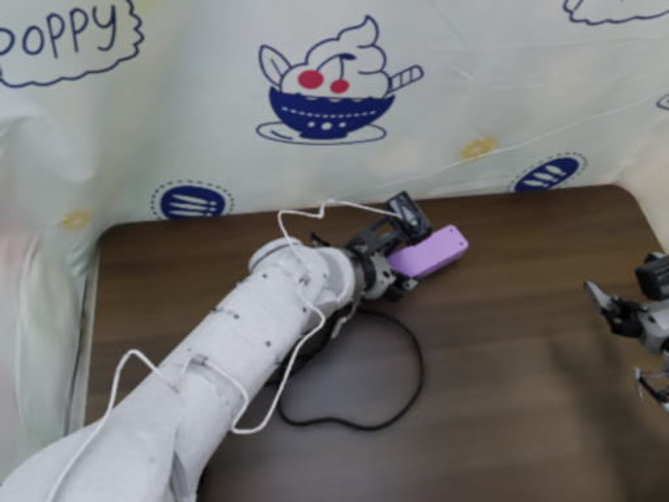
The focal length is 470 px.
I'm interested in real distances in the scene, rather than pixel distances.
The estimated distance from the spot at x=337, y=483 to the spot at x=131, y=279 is eighteen inches.
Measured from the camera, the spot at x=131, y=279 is thirty inches away.
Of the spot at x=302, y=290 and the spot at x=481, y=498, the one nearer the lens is the spot at x=302, y=290.
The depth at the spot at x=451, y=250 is thirty inches.
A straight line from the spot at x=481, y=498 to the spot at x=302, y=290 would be sixteen inches long.
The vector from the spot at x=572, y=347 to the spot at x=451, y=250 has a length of ten inches.
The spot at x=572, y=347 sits thirty inches from the camera.
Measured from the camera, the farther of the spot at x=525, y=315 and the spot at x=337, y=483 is the spot at x=525, y=315.
